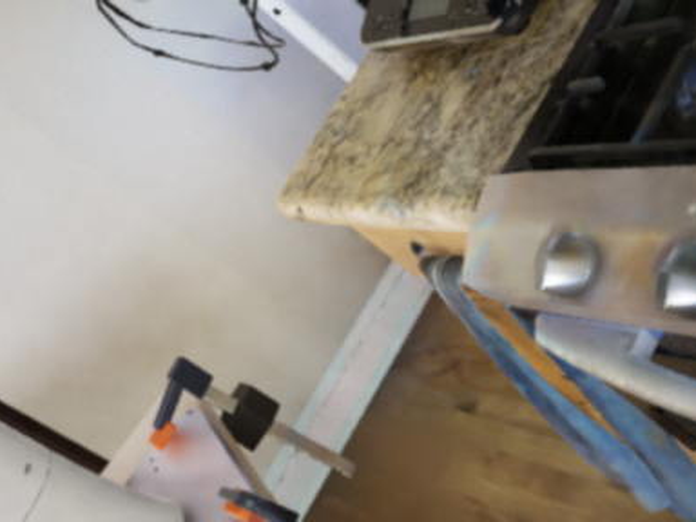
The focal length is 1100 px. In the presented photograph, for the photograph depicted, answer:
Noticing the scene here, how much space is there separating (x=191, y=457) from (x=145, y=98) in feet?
4.545

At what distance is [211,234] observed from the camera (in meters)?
2.461

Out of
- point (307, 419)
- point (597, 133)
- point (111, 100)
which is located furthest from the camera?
point (307, 419)

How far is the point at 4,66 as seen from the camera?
2.228 metres

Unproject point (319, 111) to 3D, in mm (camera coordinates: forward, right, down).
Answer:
(2578, -66, -350)

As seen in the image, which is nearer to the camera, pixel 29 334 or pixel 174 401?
pixel 174 401

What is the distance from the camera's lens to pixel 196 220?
8.013ft

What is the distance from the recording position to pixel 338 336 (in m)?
2.630

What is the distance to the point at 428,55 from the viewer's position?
1.198 metres

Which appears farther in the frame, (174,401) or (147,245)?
(147,245)

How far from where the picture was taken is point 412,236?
1.164 meters

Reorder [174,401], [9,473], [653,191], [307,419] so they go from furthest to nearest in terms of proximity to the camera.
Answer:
[307,419] → [174,401] → [9,473] → [653,191]

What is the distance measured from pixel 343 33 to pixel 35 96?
27.26 inches

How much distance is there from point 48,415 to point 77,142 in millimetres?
572

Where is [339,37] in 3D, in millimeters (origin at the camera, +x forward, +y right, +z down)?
(2488, -18, -506)

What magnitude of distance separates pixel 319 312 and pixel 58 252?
62.9cm

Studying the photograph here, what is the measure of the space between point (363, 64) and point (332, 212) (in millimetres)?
250

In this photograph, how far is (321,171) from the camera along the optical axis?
4.054ft

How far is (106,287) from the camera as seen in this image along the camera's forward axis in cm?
235.1

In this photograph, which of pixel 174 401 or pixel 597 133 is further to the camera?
pixel 174 401

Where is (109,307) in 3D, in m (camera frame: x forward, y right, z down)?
(2.357, -0.507, 0.098)

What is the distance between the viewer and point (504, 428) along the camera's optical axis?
2208 millimetres

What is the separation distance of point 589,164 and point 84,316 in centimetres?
164.4
